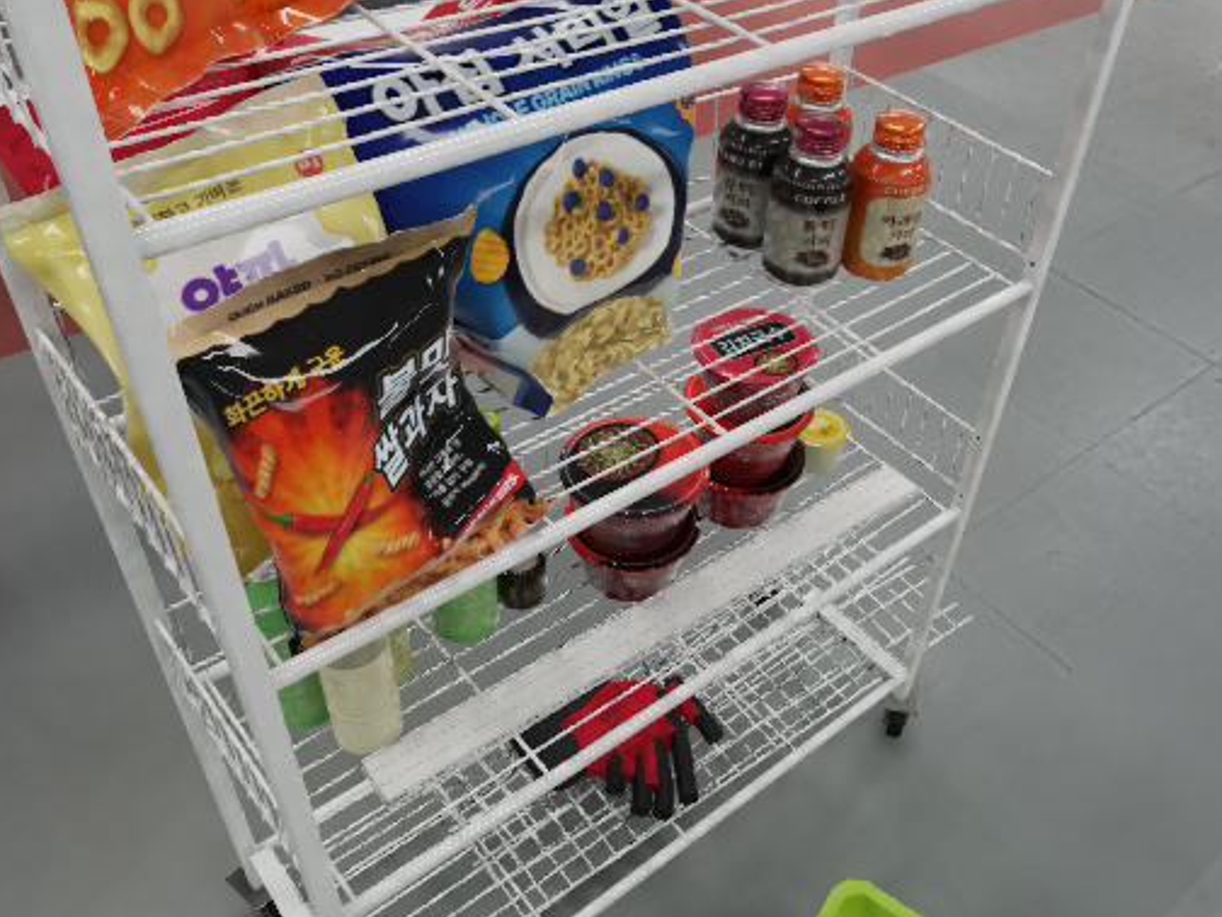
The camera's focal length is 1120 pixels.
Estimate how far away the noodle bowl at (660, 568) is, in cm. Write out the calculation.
Real size ≈ 10.2 cm
Opposite edges: (584, 572), (695, 545)
Size in the image = √((695 − 584)² + (572 − 545)²) = 114 px
Distance from the camera = focal length × real size / size in the image = 1120 × 10.2 / 114 = 100.2 cm
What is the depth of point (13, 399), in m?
1.679
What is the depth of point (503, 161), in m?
0.685
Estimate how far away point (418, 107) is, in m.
0.663
